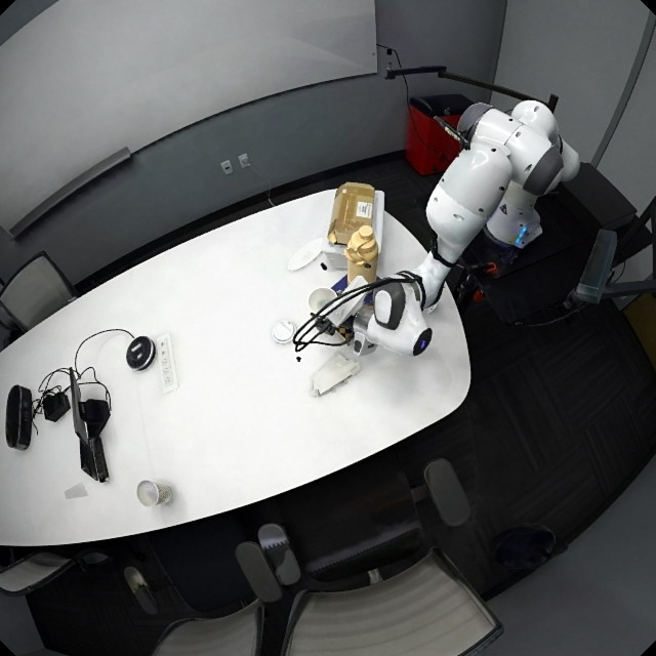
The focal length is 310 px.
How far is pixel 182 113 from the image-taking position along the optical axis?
1.490 metres

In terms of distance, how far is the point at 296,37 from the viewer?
1.304 m

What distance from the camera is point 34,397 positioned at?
1.039m

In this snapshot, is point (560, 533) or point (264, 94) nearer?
point (560, 533)

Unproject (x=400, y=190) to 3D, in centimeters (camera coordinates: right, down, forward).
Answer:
(58.5, -111.6, 231.5)

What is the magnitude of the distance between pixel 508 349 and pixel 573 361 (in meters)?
0.505

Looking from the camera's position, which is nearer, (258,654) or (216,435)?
(258,654)

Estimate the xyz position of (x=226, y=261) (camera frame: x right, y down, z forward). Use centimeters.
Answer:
(-41.7, -27.0, 121.1)

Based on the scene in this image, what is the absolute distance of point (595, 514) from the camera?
111.0cm

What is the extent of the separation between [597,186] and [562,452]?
1.437 m

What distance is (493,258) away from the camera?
0.906 meters

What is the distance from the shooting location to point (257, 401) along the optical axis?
0.951 m

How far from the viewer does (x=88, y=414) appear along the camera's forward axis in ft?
2.941

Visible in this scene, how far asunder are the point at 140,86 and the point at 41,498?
2221 millimetres

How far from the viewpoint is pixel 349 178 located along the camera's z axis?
243.0cm

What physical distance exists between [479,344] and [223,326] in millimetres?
1418

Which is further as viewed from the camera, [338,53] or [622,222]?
[338,53]
